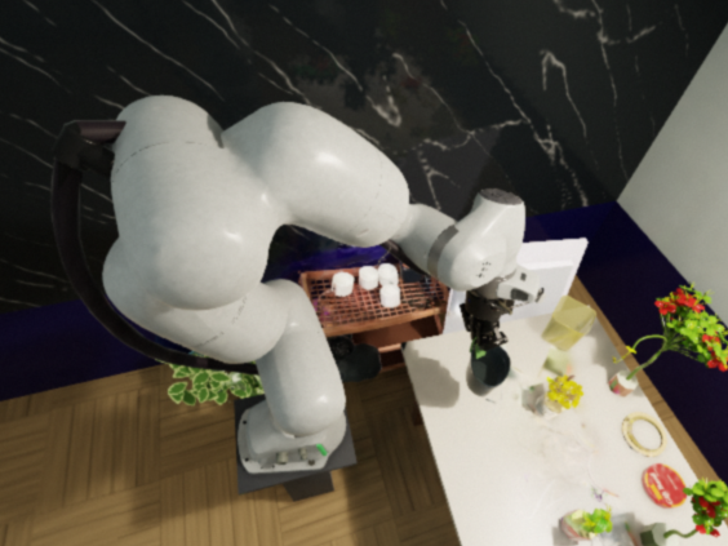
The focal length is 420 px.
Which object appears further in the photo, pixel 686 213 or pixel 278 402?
pixel 686 213

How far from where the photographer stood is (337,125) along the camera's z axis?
400 millimetres

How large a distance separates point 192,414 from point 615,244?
5.087 feet

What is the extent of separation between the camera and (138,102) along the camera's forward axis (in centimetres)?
41.1

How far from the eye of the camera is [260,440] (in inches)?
32.71

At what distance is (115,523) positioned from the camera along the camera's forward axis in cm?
116.9

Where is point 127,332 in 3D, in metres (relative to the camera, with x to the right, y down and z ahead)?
(-0.283, 0.075, 0.546)

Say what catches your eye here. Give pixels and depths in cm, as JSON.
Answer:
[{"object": "artificial yellow flowers", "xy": [551, 408], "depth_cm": 89.3}, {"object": "artificial potted plant", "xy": [711, 495], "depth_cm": 59.5}, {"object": "black plastic pot", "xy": [495, 372], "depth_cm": 86.7}, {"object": "white board", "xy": [554, 248], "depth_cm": 107.1}]

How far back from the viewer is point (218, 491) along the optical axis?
1.211 metres

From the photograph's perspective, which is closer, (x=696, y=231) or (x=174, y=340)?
(x=174, y=340)

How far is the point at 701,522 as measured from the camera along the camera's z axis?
61.0 centimetres

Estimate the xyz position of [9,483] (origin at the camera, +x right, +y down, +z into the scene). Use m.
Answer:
(-0.957, 0.580, 1.242)

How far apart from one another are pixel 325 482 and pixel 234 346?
0.759 m

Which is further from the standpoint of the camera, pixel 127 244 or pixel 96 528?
pixel 96 528

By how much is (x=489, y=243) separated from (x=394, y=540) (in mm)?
934

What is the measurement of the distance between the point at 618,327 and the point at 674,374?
10.40 inches

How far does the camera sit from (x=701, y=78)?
1072 mm

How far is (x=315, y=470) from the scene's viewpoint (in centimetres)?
86.4
